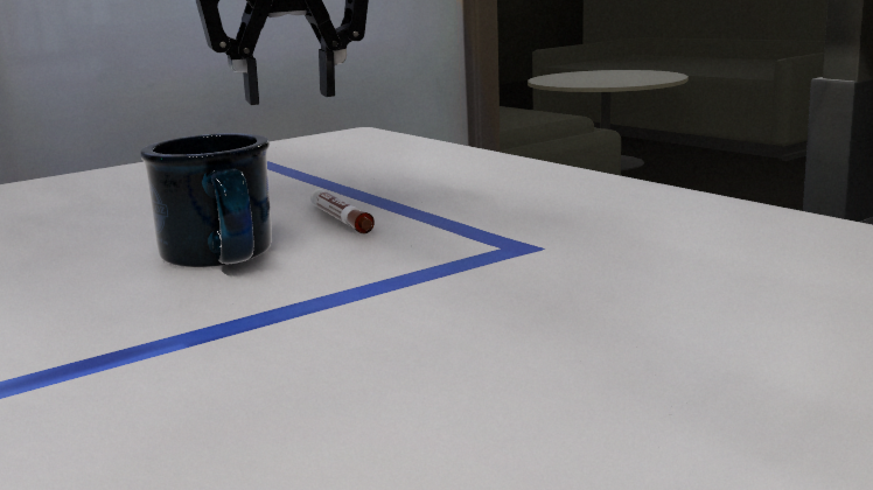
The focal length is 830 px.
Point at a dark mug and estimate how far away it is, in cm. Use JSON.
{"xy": [209, 224], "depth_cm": 64.5}
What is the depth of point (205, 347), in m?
0.507
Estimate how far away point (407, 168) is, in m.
0.978
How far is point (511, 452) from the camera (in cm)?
37.4
